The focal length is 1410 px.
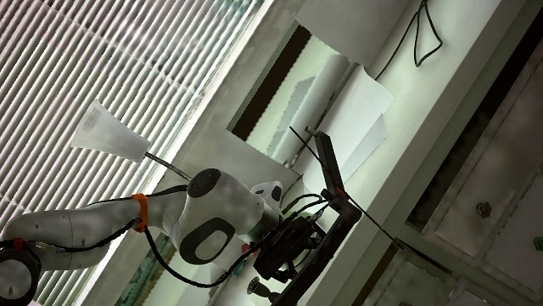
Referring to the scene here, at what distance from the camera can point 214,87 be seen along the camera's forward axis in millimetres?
3183

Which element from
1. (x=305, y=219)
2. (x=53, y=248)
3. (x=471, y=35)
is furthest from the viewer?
(x=471, y=35)

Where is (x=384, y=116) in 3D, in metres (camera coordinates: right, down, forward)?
(0.244, -0.079, 3.045)

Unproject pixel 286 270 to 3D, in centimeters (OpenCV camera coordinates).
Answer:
(2.9, 23.2, 279.5)

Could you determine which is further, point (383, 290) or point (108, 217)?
point (383, 290)

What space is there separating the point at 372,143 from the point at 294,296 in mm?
780

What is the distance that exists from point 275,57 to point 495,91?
506mm

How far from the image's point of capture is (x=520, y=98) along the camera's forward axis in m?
2.843

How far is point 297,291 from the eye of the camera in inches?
90.81

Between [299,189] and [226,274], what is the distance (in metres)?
0.569

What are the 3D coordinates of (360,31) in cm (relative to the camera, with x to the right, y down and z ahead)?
(20.4, -28.0, 325.5)

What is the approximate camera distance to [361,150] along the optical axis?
304.6 cm

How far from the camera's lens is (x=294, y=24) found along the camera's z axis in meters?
3.227

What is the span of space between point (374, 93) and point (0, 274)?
105.0cm

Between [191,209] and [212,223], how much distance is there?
0.047 meters

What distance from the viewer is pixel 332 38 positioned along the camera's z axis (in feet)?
10.654

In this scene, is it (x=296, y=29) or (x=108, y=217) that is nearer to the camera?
(x=108, y=217)

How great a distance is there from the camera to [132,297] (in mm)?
3268

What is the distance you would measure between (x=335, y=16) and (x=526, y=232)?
0.669 meters

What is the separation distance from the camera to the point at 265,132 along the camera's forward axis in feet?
10.707

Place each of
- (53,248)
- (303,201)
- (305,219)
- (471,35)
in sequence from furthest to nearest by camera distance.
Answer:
(303,201) → (471,35) → (305,219) → (53,248)

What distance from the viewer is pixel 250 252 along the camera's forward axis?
8.759 feet
